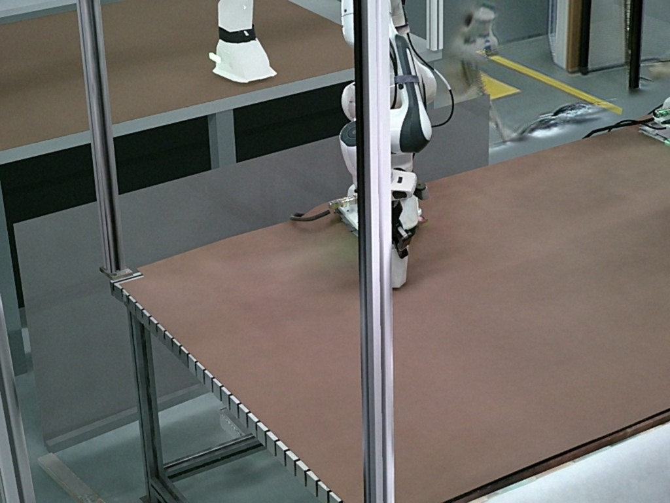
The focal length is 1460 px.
### Which of the spot at (519, 478) and the spot at (663, 166) is the camera farther from?
The spot at (663, 166)

### Please determine whether the spot at (401, 260) is closer to the camera than the spot at (188, 180). Yes or no?
Yes

### What distance is the spot at (159, 211) from the camera at (feet)?
13 feet

### Range to the spot at (494, 349) (feet)?
10 feet

### Depth reading at the spot at (97, 354) (feet)?
14 feet

### Find the real distance, not the image one, between the spot at (663, 166) and the spot at (159, 211). Use feet.
5 feet

### Straight-line distance, the spot at (188, 180) to the spot at (494, 349) (feet)?
4 feet

